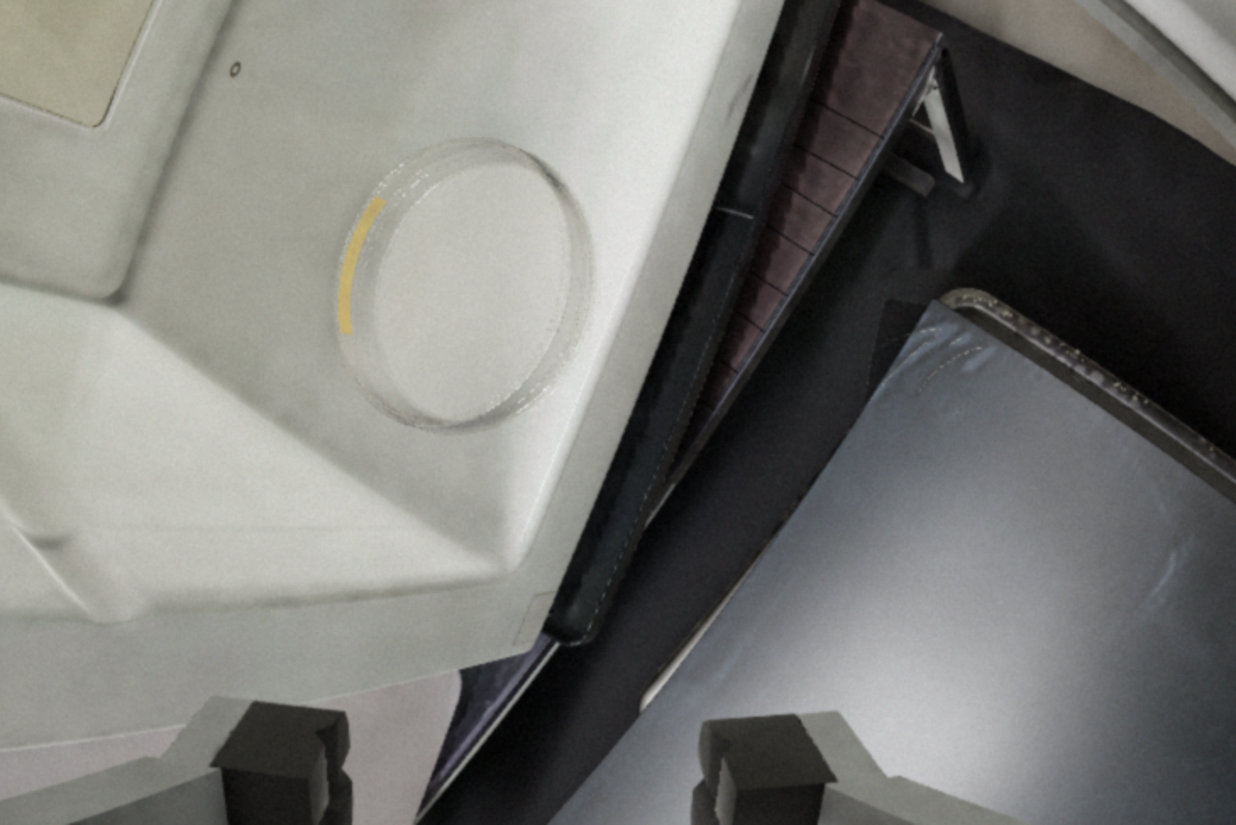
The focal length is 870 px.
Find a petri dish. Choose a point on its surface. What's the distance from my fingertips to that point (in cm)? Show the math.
Where the fingertips would meet: at (523, 768), depth ~ 8.6 cm
Petri dish: at (429, 321), depth ~ 26.6 cm
Ahead = object depth - fingertip depth = 26.6 - 8.6 = 18.0 cm
Right of the fingertips ~ -2.8 cm
Down from the fingertips ~ -5.1 cm
Total distance = sqrt(ahead**2 + right**2 + down**2) = sqrt(18.0**2 + (-2.8)**2 + (-5.1)**2) = 18.9 cm
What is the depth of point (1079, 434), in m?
0.247
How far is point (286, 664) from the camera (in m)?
0.188
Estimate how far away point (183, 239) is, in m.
0.381
